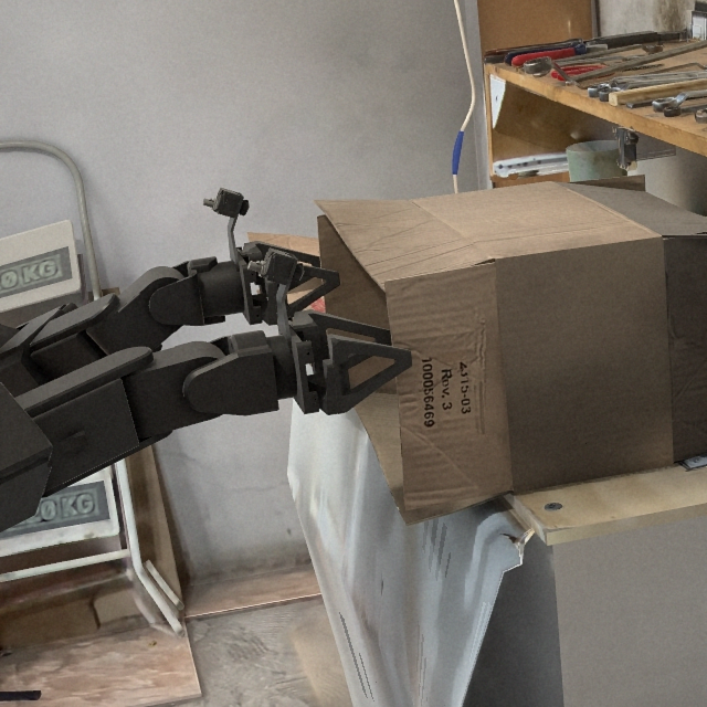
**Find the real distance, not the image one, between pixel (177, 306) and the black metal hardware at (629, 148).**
~0.57 meters

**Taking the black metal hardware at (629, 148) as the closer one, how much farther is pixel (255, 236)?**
~0.52 meters

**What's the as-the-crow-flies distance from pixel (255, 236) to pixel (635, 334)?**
~1.00 meters

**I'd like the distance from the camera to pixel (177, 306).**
~1.73 meters

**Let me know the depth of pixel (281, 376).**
~1.45 meters

